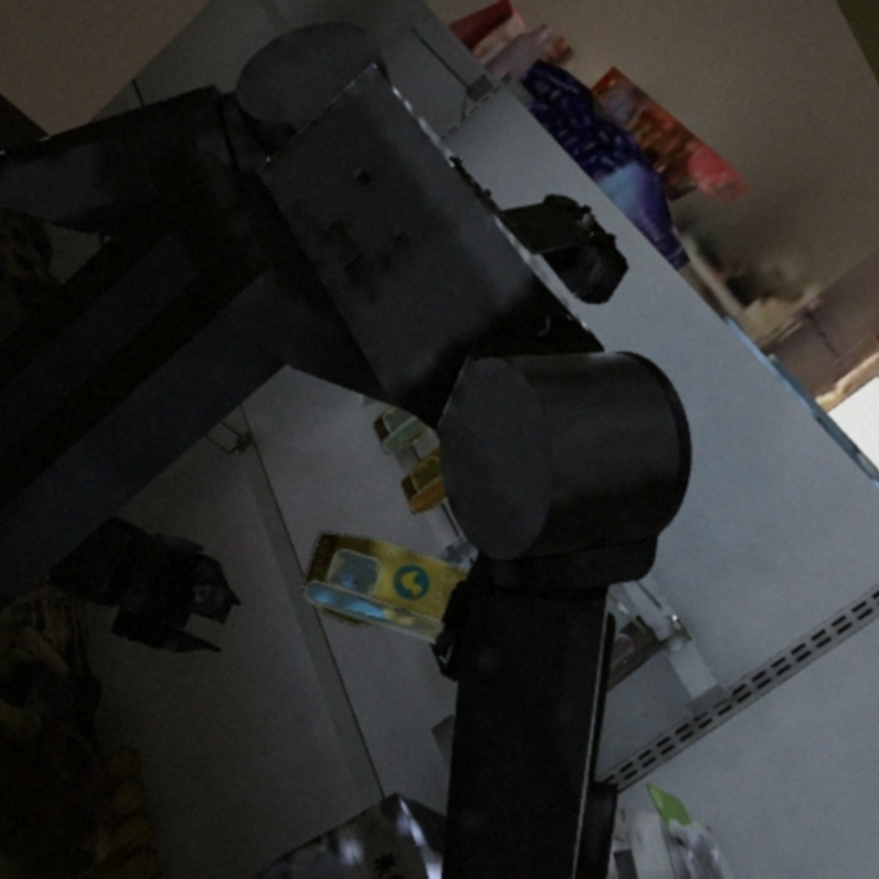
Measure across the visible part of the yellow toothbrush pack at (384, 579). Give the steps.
Physical size ≈ 8.4 cm
Opposite edges: (369, 626), (395, 546)
Apparent size = √((395 − 369)² + (626 − 546)²) = 84 px
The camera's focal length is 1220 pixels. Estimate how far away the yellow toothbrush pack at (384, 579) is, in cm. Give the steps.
Depth = focal length × physical size / apparent size = 1220 × 8.4 / 84 = 122.0 cm
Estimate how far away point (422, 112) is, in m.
2.221
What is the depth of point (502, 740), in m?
0.744
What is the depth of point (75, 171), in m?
0.980
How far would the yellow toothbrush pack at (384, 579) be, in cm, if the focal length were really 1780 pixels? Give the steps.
Depth = focal length × physical size / apparent size = 1780 × 8.4 / 84 = 178.0 cm
